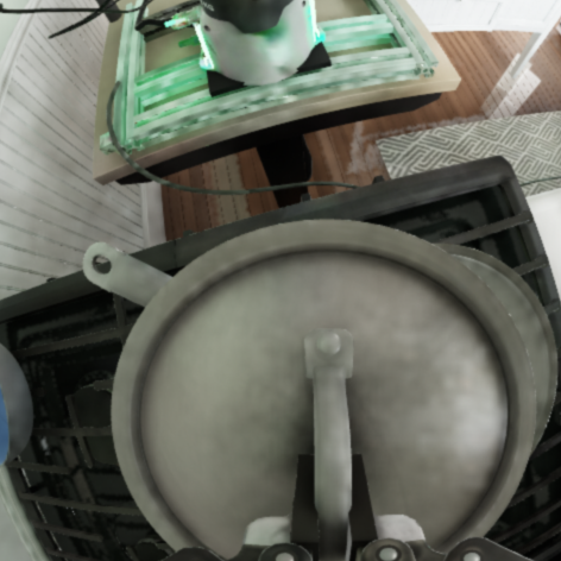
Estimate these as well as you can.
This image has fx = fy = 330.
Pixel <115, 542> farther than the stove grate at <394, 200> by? 5.9 cm
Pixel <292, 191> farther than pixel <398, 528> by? 76.3 cm
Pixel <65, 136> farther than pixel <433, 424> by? 61.3 cm
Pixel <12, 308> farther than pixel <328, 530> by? 26.3 cm
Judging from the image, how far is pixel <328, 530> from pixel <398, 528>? 1.8 cm
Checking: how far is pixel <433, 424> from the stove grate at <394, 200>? 22.9 cm
